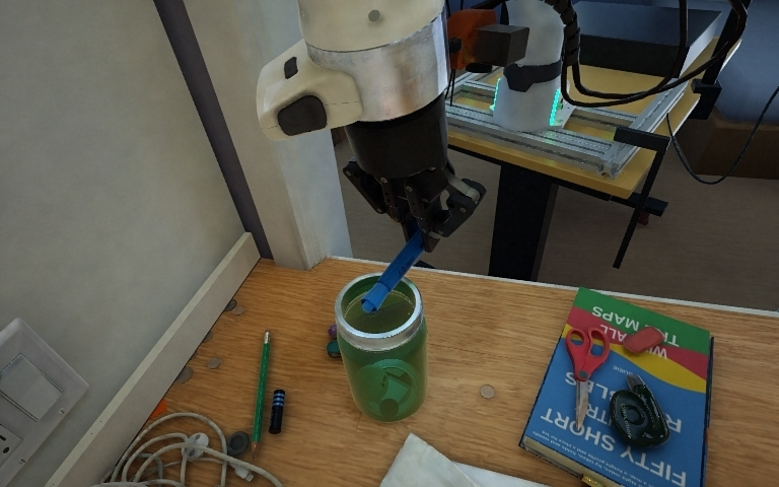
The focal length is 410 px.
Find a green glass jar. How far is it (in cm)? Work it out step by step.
Pixel: (381, 380)
Edges: (348, 378), (428, 366)
Size in pixels = √((428 − 348)² + (378 − 366)²) = 81 px
Physical size ≈ 8.7 cm
Distance from the camera = focal length × physical size ÷ size in pixels = 410 × 8.7 ÷ 81 = 44.0 cm
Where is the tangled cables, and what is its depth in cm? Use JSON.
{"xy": [158, 481], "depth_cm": 42.6}
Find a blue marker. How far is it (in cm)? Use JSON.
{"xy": [416, 248], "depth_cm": 40.2}
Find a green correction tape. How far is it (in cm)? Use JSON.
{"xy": [627, 411], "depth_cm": 42.0}
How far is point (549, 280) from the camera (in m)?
1.597
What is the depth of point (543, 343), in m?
0.546
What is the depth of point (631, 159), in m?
0.881
